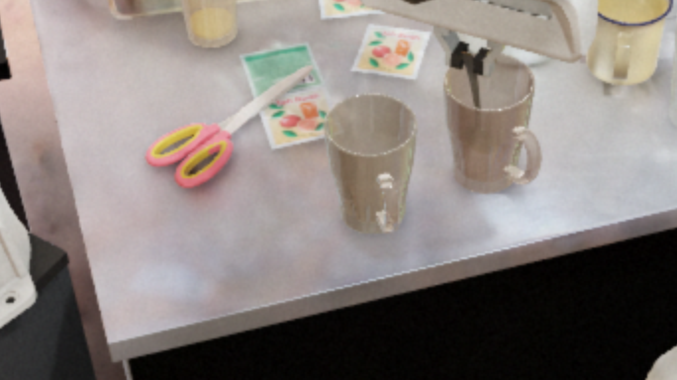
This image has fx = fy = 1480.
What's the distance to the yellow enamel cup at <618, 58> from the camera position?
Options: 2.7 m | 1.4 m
1.4 m
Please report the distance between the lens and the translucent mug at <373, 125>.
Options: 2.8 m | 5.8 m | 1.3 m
1.3 m
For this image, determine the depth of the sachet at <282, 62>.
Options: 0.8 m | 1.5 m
1.5 m
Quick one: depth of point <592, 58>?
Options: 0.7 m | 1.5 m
1.5 m
